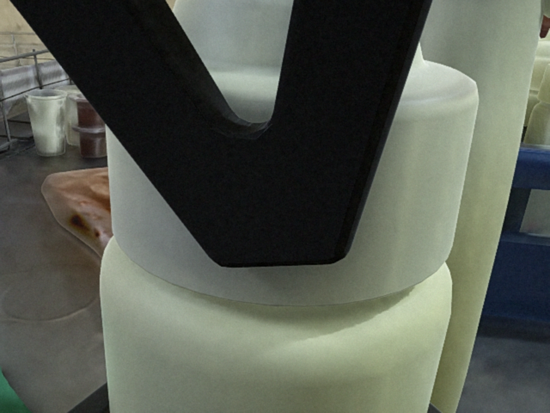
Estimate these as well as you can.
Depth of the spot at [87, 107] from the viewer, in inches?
21.1 in
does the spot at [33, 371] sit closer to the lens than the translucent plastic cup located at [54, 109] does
yes
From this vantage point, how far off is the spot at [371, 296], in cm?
6.0 cm
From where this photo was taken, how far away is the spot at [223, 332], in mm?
60 mm
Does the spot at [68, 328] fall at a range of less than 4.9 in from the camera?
no
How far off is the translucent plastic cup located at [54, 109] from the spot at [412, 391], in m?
0.545 m
